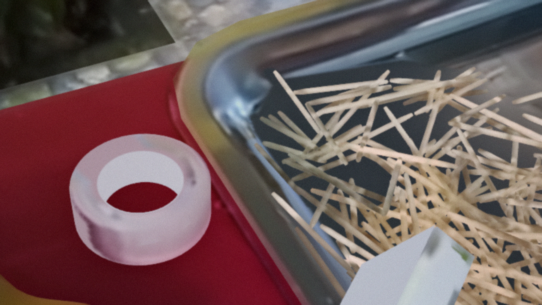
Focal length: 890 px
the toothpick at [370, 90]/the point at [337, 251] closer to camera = point at [337, 251]
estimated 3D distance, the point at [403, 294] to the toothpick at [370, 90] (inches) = 7.9
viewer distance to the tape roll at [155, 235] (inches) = 10.6
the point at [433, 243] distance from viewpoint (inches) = 5.6
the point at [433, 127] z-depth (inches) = 12.9
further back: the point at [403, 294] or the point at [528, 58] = point at [528, 58]
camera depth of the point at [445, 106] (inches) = 13.2
